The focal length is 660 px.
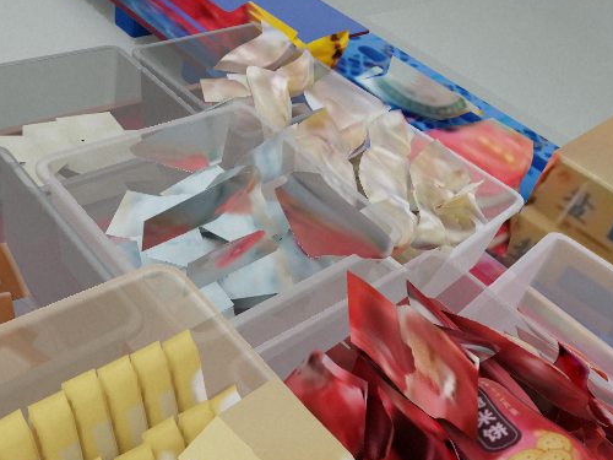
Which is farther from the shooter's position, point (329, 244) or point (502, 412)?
point (329, 244)

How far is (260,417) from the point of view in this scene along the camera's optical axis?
15.53 inches

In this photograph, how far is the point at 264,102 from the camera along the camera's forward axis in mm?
974

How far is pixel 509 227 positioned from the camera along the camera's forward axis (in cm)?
186.9

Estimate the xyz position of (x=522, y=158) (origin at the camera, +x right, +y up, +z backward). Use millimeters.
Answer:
(646, 214, -1965)

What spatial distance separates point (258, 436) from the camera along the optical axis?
385mm

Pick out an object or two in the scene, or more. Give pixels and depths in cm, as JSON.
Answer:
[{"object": "wrapped snack", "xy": [281, 46], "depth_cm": 111.1}]

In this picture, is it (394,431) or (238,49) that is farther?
(238,49)

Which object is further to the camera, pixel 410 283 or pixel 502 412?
pixel 410 283

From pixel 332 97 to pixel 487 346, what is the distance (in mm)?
615

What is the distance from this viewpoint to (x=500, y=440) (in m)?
0.493

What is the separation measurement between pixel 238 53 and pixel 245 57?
0.014 m

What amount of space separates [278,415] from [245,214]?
406 millimetres

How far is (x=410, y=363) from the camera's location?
0.510 metres

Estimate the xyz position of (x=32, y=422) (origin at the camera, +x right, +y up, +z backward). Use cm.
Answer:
(-17.1, -11.9, -41.0)

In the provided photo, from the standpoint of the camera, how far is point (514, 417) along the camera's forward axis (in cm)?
50.6

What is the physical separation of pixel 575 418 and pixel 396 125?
0.562 m

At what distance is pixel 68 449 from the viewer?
42.2 cm
